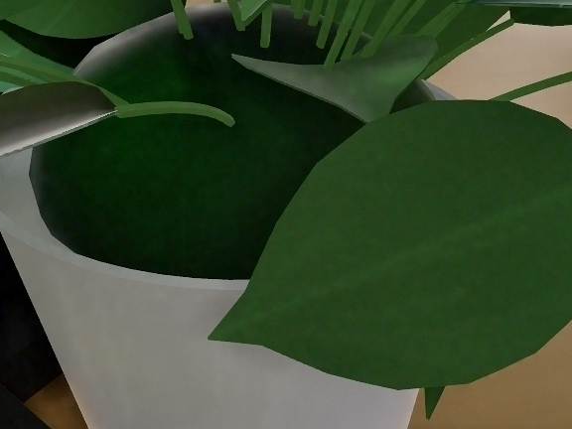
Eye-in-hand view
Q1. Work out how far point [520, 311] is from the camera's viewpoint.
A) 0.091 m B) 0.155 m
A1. A

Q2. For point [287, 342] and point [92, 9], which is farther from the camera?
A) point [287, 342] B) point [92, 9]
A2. B

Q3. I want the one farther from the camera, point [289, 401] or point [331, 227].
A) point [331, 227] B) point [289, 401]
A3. B

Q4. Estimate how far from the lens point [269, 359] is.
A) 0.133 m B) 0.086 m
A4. A

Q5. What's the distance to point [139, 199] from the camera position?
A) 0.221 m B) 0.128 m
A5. B

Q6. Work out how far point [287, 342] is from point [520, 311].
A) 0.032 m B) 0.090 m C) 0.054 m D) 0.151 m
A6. A

